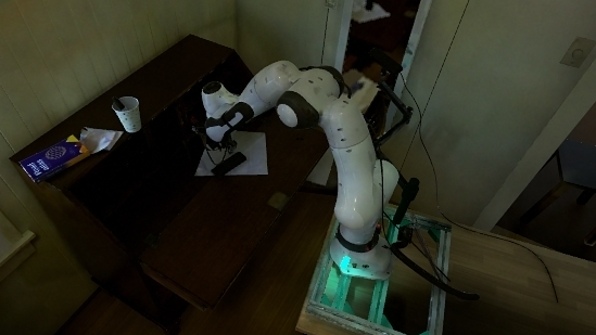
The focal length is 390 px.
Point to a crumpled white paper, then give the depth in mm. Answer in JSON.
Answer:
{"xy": [91, 140], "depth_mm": 1356}

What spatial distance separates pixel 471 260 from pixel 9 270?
1.782 m

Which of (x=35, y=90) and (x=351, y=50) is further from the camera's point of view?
(x=351, y=50)

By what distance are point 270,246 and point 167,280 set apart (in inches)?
41.47

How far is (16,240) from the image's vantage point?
1.447 meters

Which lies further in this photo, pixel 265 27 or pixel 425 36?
pixel 265 27

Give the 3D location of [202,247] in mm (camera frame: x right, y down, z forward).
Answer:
(-354, 297, 1400)

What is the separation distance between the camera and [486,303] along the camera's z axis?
1.337 m

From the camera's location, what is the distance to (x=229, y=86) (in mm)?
1978

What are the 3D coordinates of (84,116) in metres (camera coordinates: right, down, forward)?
(-0.830, -0.197, 1.448)

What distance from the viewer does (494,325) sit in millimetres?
1286

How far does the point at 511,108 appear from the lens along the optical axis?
1845 mm

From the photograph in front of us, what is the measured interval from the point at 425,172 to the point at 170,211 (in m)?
1.512

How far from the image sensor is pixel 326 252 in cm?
138.1

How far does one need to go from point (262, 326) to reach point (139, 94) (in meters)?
1.307

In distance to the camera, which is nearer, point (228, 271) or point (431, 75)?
point (228, 271)

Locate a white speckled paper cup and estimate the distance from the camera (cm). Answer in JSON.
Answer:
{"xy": [131, 120], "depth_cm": 136.1}

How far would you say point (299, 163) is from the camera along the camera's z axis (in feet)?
5.656

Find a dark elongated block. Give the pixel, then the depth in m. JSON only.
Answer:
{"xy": [218, 171], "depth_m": 1.616}

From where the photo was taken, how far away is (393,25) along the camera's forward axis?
182.5 centimetres
